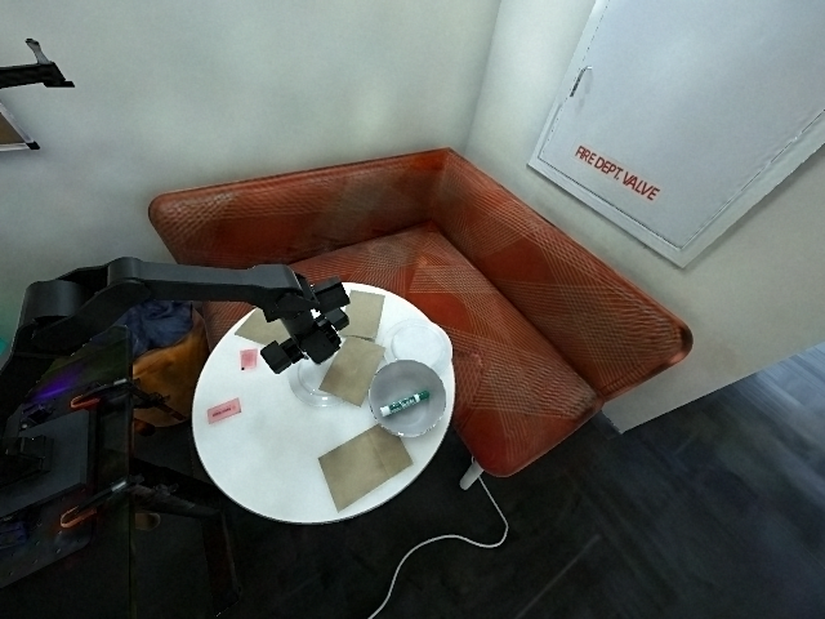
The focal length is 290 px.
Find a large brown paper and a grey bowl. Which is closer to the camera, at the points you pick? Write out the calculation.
Large brown paper: pixel (355, 481), depth ≈ 58.2 cm
Grey bowl: pixel (409, 379), depth ≈ 71.9 cm
Depths: 58.2 < 71.9
Closer to the camera: large brown paper
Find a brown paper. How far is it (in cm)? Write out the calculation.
Position in the image: (342, 381)
Edges: (339, 398), (364, 340)
Size in the image = √((364 - 339)² + (398 - 340)²) = 63 px
Real size ≈ 16.1 cm
Distance = focal length × real size / size in the image = 290 × 16.1 / 63 = 74.1 cm
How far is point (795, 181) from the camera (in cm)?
69.8
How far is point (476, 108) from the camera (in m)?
1.465
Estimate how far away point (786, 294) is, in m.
0.769
